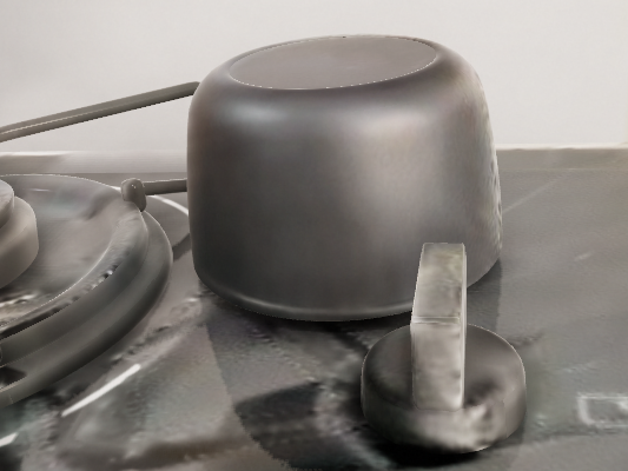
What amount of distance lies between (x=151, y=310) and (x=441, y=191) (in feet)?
0.318

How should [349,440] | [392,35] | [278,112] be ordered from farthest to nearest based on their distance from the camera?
[392,35], [278,112], [349,440]

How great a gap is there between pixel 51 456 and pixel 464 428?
9.7 centimetres

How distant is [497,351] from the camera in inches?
7.42

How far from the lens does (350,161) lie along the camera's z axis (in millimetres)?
205

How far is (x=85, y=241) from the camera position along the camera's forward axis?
0.273 m

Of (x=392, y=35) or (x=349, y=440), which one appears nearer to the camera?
(x=349, y=440)

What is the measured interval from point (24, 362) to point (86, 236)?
72 mm

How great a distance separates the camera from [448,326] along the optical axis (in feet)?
0.538

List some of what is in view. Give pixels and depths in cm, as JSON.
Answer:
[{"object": "stove burner", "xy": [86, 282], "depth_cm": 23.4}]

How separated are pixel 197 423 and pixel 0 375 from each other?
5.7 cm

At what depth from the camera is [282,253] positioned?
0.709 feet

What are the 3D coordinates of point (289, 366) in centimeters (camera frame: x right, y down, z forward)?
(-0.7, 3.5, 21.3)

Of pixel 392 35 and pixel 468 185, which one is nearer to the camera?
pixel 468 185

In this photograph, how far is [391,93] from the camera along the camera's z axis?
0.208 meters

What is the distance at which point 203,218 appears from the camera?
233mm

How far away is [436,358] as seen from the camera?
0.167 m

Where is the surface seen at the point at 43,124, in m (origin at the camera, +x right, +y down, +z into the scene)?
(-0.091, -0.037, 0.266)
